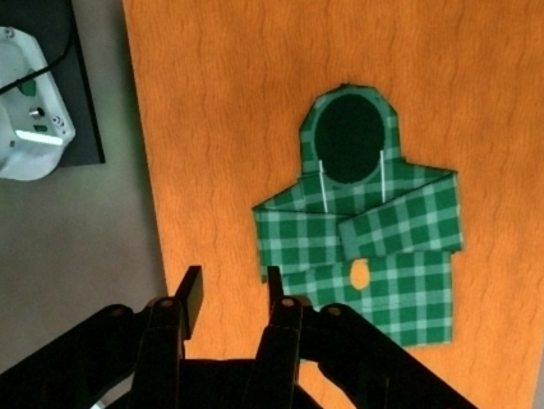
The move that takes the tool tip to the point at (390, 21), in its own frame, is 0.175 m right, 0.225 m up and 0.238 m forward.
The along-axis distance from the fingertips to the point at (291, 235) works out to 0.229 m.
Straight-line range from the fingertips to the point at (383, 242): 0.301 m.
